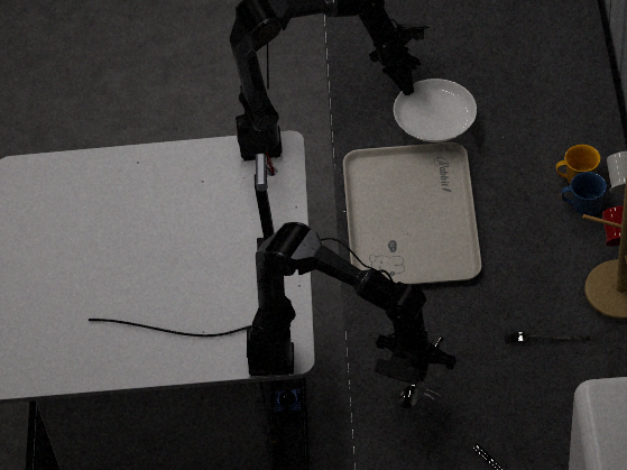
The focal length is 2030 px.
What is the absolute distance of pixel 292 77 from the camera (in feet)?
19.023

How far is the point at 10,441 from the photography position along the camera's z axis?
510.6 cm

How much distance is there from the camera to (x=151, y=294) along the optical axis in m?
4.405

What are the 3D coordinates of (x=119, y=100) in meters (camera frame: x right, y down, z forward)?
(-0.555, -0.385, 5.786)

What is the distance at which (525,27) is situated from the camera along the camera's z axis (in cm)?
468.1

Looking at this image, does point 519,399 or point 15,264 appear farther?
point 15,264

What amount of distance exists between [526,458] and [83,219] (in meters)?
1.197

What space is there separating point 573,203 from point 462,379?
0.497 meters

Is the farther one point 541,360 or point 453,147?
point 453,147

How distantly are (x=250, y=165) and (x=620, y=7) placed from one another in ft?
2.969

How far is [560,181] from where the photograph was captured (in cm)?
439.9

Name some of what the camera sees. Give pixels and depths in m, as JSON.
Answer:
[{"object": "white plate", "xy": [436, 103], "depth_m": 4.492}, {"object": "wooden mug tree", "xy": [606, 294], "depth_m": 4.192}, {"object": "blue mug", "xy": [589, 192], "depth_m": 4.366}, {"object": "yellow mug", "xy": [590, 155], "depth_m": 4.378}, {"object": "cream tray", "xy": [425, 223], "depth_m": 4.348}]

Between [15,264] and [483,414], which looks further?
[15,264]

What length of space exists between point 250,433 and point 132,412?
28.2cm

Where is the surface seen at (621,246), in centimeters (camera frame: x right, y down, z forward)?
(62.0, 2.3, 407.4)

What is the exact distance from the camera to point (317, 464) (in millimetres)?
5010

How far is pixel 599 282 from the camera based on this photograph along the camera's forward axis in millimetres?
4212

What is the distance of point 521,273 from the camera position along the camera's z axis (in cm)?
425.5
